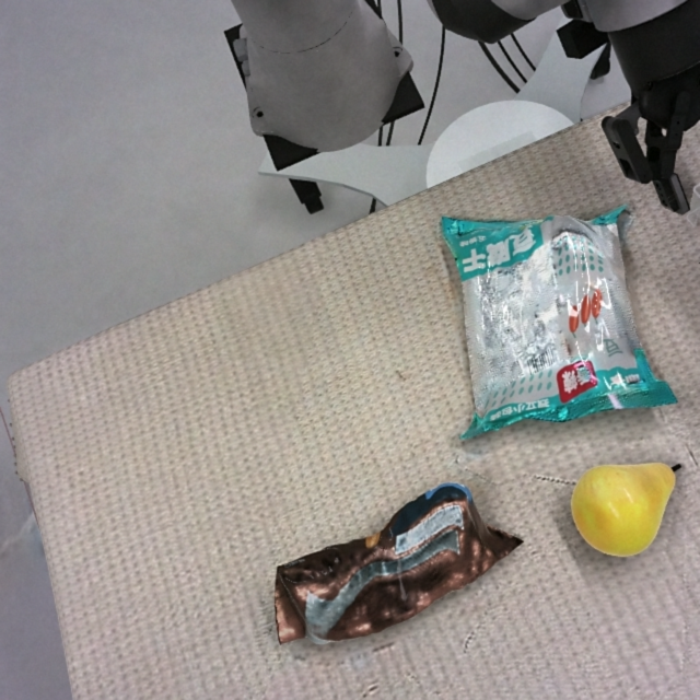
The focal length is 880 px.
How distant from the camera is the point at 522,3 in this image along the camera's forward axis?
0.570 m

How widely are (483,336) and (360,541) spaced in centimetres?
21.7

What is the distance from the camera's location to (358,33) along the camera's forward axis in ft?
2.738

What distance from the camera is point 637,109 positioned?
69.3 centimetres

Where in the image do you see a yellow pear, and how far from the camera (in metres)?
[630, 511], 0.674 metres

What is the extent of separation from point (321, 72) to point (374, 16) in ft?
0.293

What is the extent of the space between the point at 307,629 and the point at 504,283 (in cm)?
34.9

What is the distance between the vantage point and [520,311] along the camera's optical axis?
2.599ft

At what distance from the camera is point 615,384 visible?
741mm

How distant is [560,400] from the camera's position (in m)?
0.751

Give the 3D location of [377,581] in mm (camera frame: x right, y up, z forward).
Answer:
(23, -190, 721)

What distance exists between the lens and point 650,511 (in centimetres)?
67.8

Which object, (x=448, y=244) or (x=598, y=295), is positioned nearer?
(x=598, y=295)

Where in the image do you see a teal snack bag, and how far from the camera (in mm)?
(520, 279), 797 mm

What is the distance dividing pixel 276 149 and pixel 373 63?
0.139 meters

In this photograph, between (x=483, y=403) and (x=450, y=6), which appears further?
(x=483, y=403)

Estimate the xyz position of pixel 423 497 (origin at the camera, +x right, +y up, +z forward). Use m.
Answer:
(0.061, -0.122, 0.729)

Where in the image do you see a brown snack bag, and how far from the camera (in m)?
(348, 581), 0.709 m

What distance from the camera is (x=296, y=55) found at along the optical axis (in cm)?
81.1
